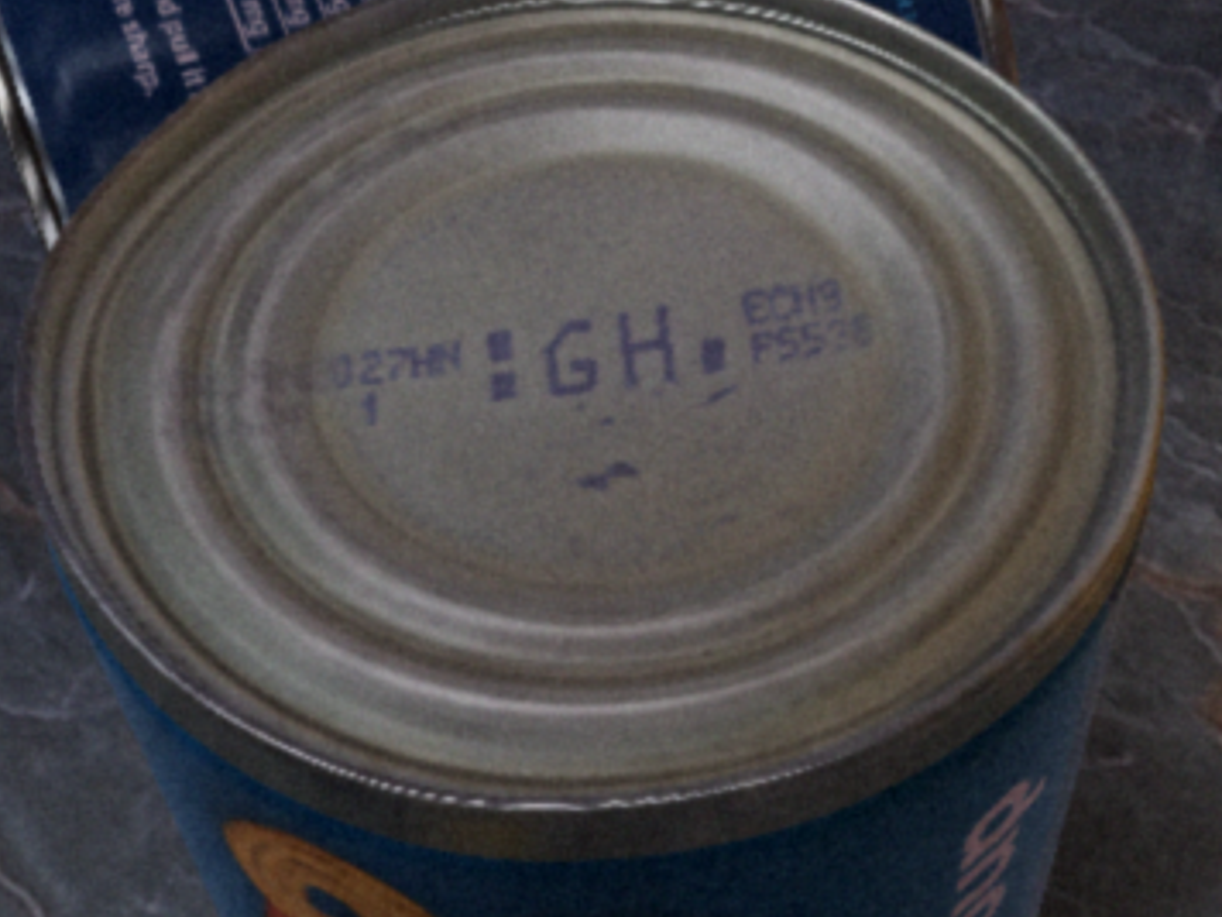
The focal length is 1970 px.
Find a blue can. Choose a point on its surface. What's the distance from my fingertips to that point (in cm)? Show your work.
Where the fingertips would meet: at (674, 876), depth ≈ 11.3 cm
Blue can: at (441, 389), depth ≈ 14.8 cm
Ahead = object depth − fingertip depth = 14.8 − 11.3 = 3.5 cm
Right of the fingertips ≈ -1.9 cm
Down from the fingertips ≈ -3.0 cm
Distance = √(ahead² + right² + down²) = √(3.5² + (-1.9)² + (-3.0)²) = 5.0 cm
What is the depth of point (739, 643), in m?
0.133
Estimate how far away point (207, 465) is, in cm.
14.2
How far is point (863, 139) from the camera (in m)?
0.163
